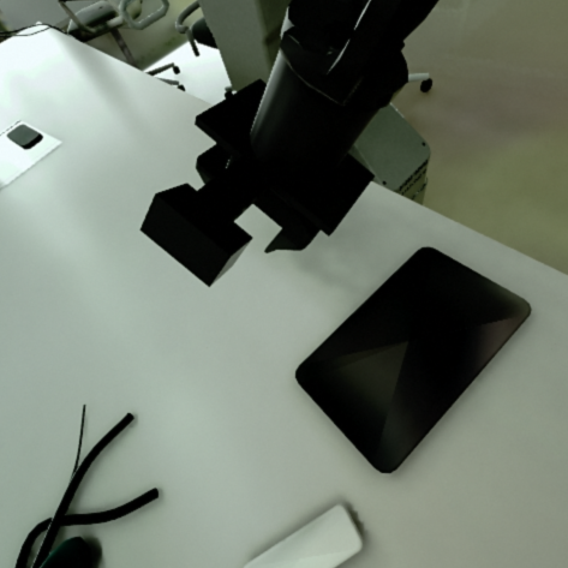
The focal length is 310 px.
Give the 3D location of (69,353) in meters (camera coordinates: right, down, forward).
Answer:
(-0.229, 0.074, 0.331)

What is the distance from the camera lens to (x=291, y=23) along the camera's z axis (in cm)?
12.5

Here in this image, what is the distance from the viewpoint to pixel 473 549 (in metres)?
0.190

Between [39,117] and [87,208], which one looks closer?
[87,208]

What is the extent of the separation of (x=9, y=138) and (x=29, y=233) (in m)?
0.346

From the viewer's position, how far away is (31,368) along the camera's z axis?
33.3cm

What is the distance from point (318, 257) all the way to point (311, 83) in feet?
0.671

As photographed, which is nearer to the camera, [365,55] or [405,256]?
[365,55]

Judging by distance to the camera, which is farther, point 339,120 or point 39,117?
point 39,117

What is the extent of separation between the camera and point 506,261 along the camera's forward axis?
27.3 cm

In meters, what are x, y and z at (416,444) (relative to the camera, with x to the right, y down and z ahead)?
(0.088, 0.107, 0.214)

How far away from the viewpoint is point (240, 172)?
152 millimetres

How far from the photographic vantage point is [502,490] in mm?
200

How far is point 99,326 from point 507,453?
1.234 feet

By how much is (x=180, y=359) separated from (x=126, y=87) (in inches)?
25.92

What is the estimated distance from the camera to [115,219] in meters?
0.431

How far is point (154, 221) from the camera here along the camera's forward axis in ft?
0.458
